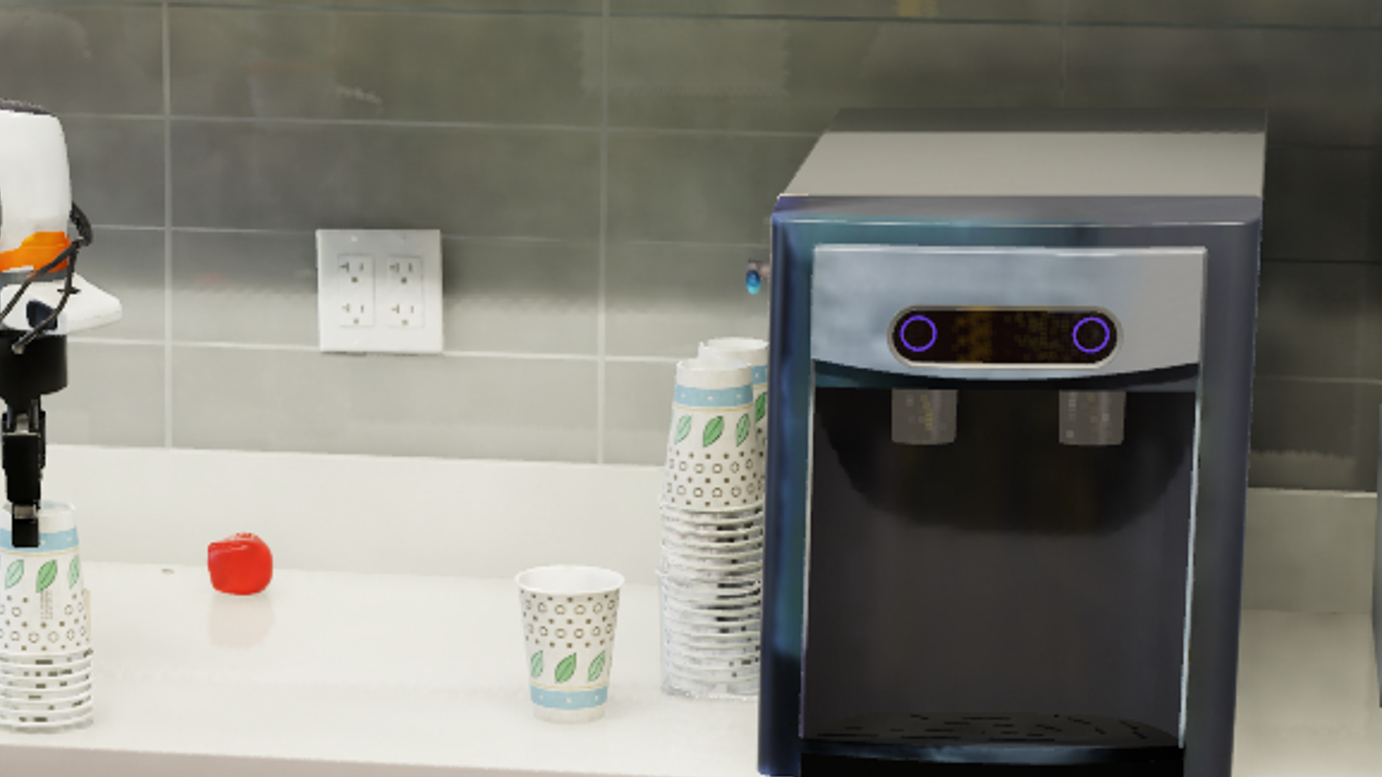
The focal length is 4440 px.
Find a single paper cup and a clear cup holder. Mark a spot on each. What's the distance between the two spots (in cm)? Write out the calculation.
Single paper cup: at (570, 668), depth ≈ 357.1 cm
Clear cup holder: at (730, 601), depth ≈ 363.9 cm
Gap in the image plane ≈ 14.3 cm
Depth gap = 363.9 - 357.1 = 6.8 cm
Total distance = sqrt(gap in the image plane^2 + depth gap^2) = sqrt(14.3^2 + 6.8^2) = 15.8 cm
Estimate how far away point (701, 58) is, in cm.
392.9
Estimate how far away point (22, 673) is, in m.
3.56
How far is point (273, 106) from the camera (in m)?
4.00
